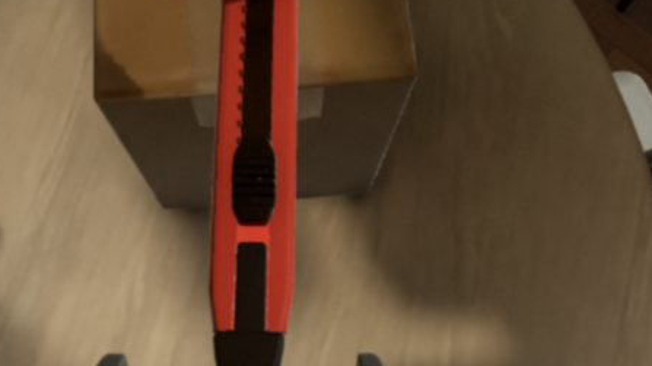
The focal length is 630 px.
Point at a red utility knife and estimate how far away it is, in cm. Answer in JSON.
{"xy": [254, 2], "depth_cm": 14.3}
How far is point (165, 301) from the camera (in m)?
0.319
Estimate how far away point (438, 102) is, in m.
0.351
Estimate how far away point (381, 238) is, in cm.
32.9
